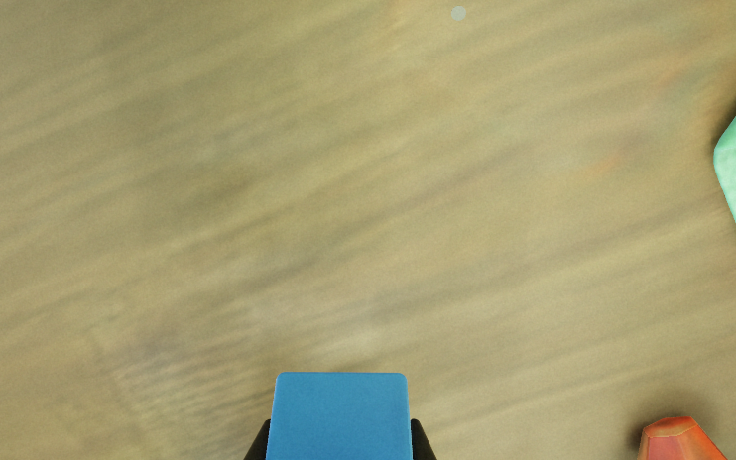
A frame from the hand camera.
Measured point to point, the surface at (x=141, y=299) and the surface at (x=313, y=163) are 6.1 cm apart.
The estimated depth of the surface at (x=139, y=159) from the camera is 20.5 cm.
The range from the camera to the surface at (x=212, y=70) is 19.4 cm.
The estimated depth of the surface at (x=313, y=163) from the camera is 20.6 cm.
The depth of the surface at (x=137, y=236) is 21.6 cm.
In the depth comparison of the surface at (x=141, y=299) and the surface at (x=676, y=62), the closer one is the surface at (x=676, y=62).
